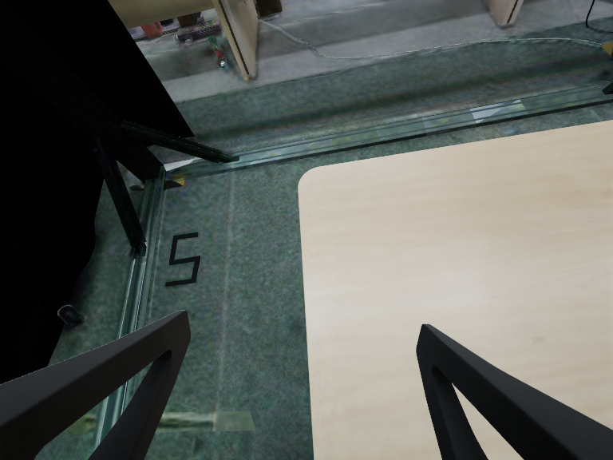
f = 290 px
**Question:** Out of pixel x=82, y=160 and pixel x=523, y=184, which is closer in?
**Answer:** Pixel x=523, y=184.

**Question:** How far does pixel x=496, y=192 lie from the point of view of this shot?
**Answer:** 291 mm.

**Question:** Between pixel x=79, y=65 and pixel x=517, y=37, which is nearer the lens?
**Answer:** Pixel x=79, y=65.

